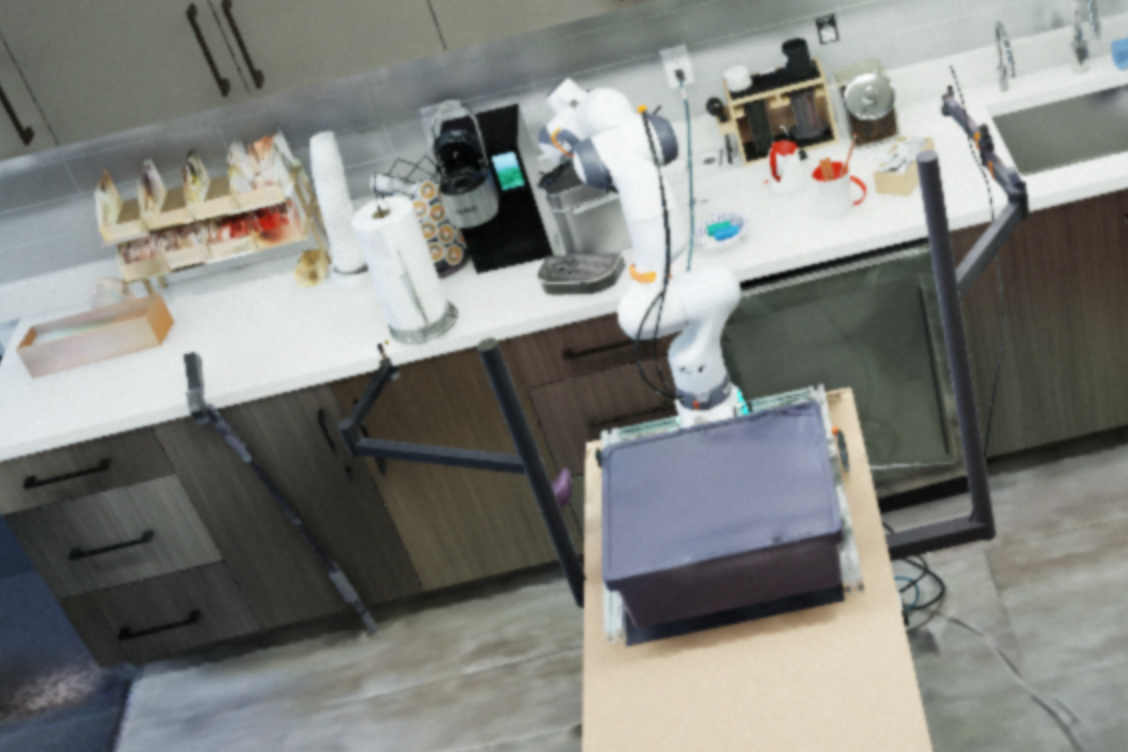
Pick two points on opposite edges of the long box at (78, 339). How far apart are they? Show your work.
True size ≈ 38.1 cm
Edge pixels: (18, 355), (171, 316)
Size in the image = √((171 - 18)² + (355 - 316)²) = 158 px
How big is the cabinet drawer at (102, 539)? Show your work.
True size ≈ 45.9 cm
Edge pixels: (28, 557), (201, 516)
Size in the image = √((201 - 28)² + (557 - 516)²) = 178 px
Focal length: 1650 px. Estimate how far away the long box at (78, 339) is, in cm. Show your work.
Depth = focal length · true size / size in the image = 1650 · 38.1 / 158 = 397.9 cm
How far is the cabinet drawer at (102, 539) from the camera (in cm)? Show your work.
Depth = focal length · true size / size in the image = 1650 · 45.9 / 178 = 425.5 cm
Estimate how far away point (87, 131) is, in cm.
382.7
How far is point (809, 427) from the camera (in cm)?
327.7
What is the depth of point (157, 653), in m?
4.414
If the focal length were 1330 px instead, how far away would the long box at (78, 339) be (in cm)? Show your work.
Depth = focal length · true size / size in the image = 1330 · 38.1 / 158 = 320.7 cm
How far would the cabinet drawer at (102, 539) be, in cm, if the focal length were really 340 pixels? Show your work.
Depth = focal length · true size / size in the image = 340 · 45.9 / 178 = 87.7 cm
